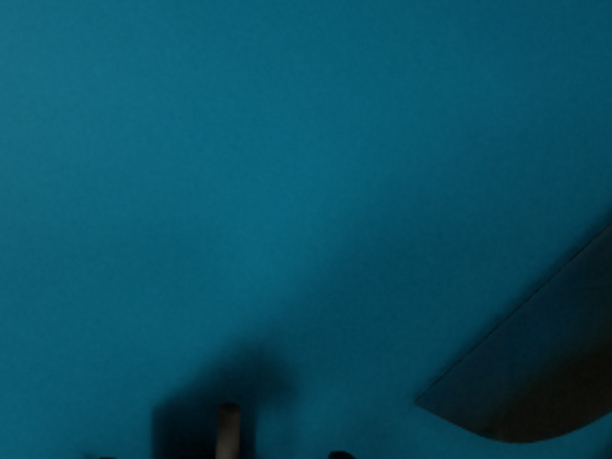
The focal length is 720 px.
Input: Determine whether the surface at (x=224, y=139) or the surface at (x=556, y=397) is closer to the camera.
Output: the surface at (x=224, y=139)
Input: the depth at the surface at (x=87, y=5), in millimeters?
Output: 91 mm
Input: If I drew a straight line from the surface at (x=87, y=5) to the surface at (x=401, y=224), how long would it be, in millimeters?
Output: 54 mm
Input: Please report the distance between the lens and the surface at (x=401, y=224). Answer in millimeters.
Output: 110 mm
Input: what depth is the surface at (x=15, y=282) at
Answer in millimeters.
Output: 106 mm
